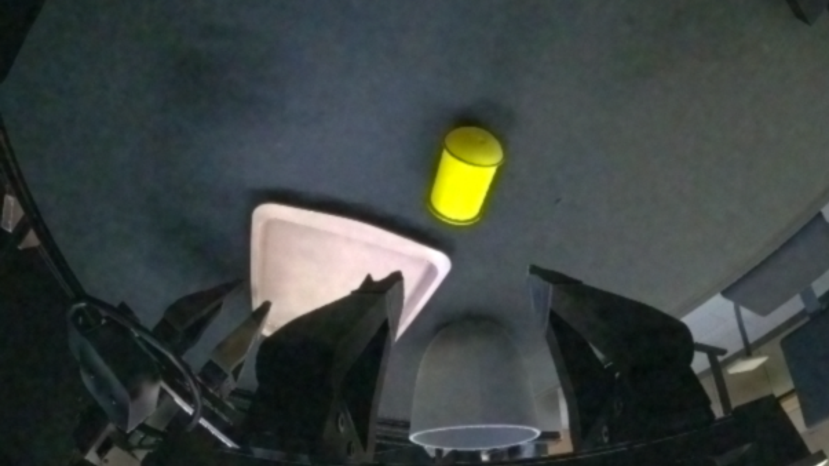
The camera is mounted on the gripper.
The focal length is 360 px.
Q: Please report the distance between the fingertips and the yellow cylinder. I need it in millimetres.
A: ~57 mm
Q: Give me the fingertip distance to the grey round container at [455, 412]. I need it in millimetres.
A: ~172 mm
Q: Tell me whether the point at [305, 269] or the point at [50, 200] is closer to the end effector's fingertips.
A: the point at [305, 269]
